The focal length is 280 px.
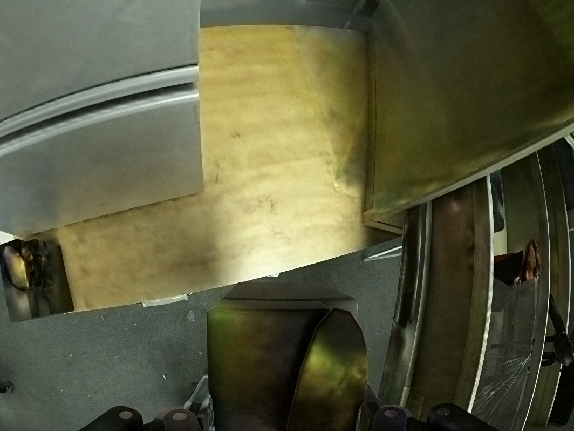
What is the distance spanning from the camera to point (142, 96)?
0.20m

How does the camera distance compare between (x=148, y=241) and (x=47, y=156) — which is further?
(x=148, y=241)

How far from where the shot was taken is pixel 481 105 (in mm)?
288

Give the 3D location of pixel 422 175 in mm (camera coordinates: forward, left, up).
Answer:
(405, -216, 62)

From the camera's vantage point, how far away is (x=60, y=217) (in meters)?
0.34

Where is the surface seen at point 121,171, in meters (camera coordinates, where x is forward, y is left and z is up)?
(0.289, 0.198, 0.051)

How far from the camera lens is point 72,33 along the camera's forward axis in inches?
4.07

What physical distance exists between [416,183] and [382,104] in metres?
0.27

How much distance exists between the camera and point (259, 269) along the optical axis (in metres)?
0.51

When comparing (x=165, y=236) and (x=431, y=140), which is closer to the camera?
(x=431, y=140)

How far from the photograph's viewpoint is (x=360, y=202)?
592 millimetres

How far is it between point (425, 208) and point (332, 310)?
0.39m

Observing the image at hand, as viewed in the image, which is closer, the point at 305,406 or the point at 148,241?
the point at 305,406

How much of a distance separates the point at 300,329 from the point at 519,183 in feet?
2.29

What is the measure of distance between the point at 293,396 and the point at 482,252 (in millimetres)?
302

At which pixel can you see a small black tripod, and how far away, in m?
(552, 311), 0.257 m

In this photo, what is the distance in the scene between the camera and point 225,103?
565mm

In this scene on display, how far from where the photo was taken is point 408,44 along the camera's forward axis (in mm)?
497
